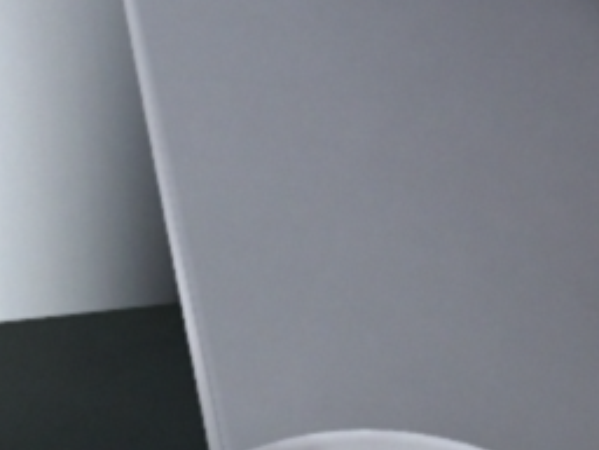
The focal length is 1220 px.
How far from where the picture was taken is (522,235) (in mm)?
360

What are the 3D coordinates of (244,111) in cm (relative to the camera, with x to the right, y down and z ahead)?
(-1.9, -3.8, 41.6)

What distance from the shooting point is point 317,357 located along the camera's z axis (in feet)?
1.03

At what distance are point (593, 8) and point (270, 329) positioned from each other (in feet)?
0.75

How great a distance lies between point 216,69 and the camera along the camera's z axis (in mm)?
440

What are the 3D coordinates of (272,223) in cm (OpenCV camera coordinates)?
(-0.8, 0.0, 36.3)

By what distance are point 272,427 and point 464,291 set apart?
7.5cm

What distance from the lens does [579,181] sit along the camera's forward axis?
15.10 inches

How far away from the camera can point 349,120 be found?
0.41 metres

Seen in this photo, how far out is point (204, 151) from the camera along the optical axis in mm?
395

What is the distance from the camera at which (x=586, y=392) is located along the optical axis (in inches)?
12.07

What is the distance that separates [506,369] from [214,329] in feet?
0.25

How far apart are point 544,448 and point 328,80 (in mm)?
183

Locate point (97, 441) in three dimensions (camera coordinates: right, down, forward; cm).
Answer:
(-19.9, 21.3, 118.0)

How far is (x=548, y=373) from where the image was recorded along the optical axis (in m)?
0.31

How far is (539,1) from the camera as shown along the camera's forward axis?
0.49 metres
